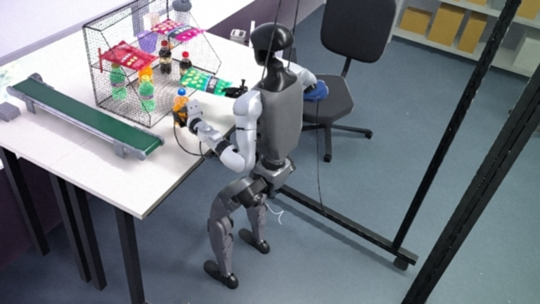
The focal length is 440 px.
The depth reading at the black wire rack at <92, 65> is 5.5 ft.
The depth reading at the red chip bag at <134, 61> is 5.4 ft.
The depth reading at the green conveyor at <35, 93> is 5.5 ft.
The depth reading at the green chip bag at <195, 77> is 5.7 ft.
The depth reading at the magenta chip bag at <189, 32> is 6.1 ft.
